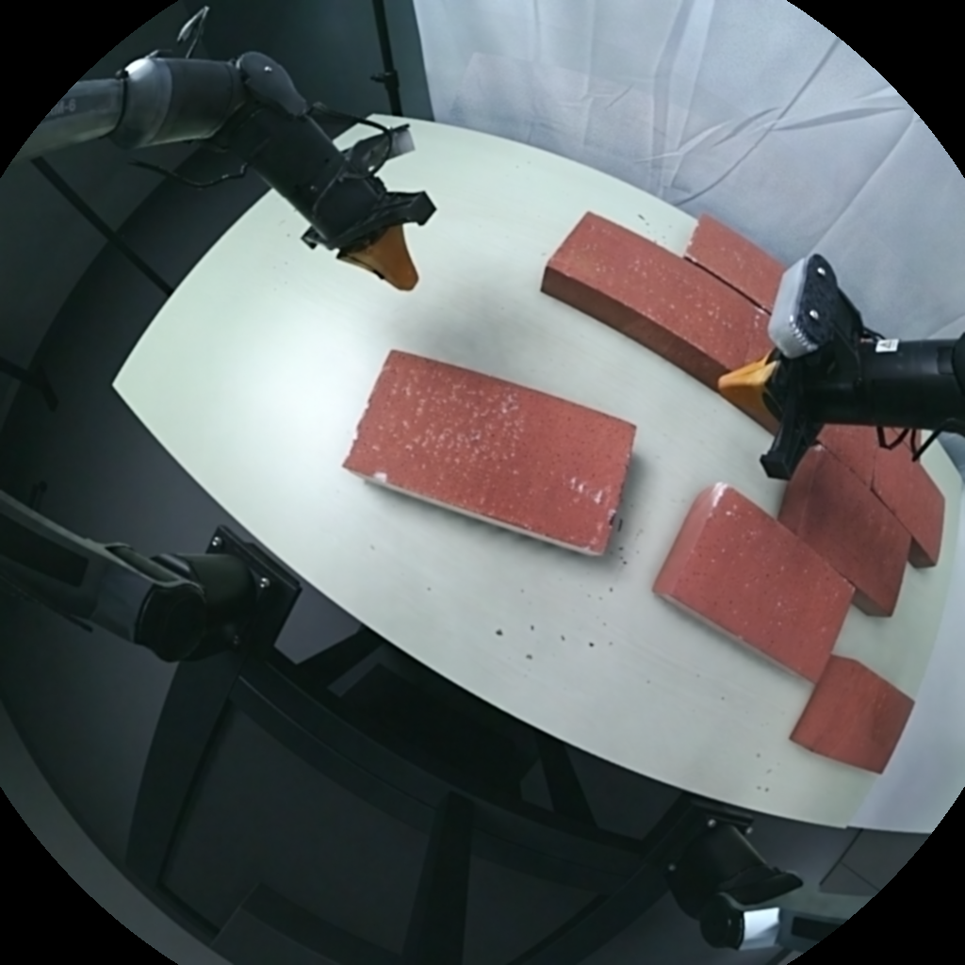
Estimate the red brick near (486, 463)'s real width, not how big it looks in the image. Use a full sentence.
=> Measured across, the red brick near (486, 463) comes to 12.1 cm.
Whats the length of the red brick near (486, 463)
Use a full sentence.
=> Tip to tip, the red brick near (486, 463) measures about 23.5 cm.
